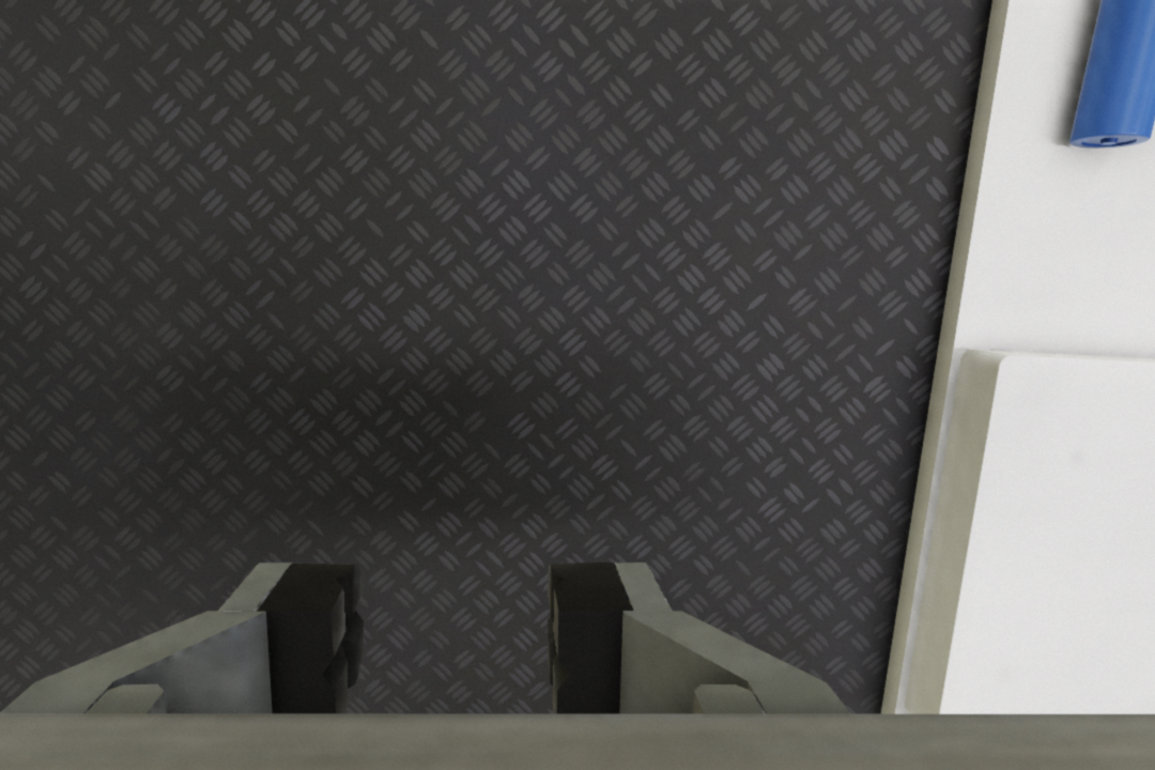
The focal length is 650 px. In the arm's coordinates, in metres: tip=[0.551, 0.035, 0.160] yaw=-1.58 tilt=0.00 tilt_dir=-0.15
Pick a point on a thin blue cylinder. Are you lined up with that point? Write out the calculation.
Thin blue cylinder: pixel (1140, 25)
Spot straight below the gripper: (475, 460)
Offset right in the picture ≈ 0.151 m
Offset up in the picture ≈ 0.107 m
Picture right, in the arm's axes = (cos(yaw), sin(yaw)) = (cos(-1.58), sin(-1.58)) = (-0.009, -1.000)
Picture up, in the arm's axes = (-sin(yaw), cos(yaw)) = (1.000, -0.009)
Move = offset right × picture right + offset up × picture up = 0.151 × (-0.009, -1.000) + 0.107 × (1.000, -0.009) = (0.106, -0.152) m
New position = tip + move = (0.551, 0.035) + (0.106, -0.152) = (0.657, -0.117) m
Distance to move = √(0.106² + (-0.152)²) = 0.185 m
Lined up (within 0.02 m)? 0.185 ≥ 0.02, so no
